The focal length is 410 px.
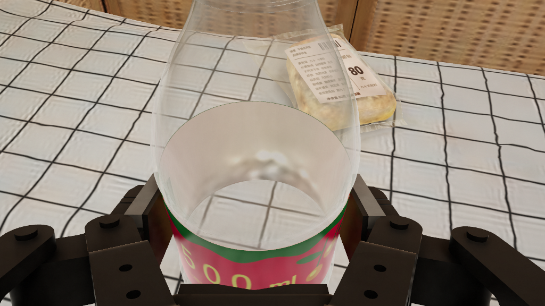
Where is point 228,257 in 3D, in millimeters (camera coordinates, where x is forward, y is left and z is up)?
(115, 12, -29)

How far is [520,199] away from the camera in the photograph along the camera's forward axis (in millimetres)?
342

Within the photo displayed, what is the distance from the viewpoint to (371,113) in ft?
1.22

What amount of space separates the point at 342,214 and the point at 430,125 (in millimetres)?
302

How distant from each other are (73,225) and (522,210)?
1.158 feet

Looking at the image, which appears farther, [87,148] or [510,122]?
[510,122]

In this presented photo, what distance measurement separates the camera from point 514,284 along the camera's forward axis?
0.281 ft

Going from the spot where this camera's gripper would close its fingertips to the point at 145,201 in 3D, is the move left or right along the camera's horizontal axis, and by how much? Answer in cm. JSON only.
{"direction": "left", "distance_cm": 3.2}

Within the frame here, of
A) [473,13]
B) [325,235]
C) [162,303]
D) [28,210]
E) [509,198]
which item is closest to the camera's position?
[162,303]

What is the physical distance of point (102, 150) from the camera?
36.1cm

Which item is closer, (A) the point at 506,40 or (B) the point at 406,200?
(B) the point at 406,200

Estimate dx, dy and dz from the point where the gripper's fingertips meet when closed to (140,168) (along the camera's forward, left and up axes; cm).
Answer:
(19.8, 10.6, 0.4)

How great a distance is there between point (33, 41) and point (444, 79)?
45.2 cm

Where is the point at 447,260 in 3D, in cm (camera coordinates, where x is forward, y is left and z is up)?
(10.3, -4.4, -2.7)

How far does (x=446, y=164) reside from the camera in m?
0.36

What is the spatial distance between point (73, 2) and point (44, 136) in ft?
1.67

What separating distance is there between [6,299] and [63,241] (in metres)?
0.22

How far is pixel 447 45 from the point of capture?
741 mm

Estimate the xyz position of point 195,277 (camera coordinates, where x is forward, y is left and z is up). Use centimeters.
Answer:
(14.1, 2.6, -4.3)

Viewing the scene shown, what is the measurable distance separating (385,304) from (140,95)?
0.38 metres

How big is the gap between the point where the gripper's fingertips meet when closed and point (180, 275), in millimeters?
162

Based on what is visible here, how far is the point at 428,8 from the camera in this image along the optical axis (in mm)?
697

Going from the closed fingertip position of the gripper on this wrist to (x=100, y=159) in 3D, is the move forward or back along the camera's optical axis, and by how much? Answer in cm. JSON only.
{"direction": "forward", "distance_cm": 20.2}

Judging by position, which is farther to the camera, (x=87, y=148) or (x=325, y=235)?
(x=87, y=148)

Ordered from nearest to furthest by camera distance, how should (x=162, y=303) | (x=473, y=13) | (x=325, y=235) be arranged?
(x=162, y=303), (x=325, y=235), (x=473, y=13)

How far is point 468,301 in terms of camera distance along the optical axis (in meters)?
0.10

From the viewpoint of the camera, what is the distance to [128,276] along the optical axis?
0.254 feet
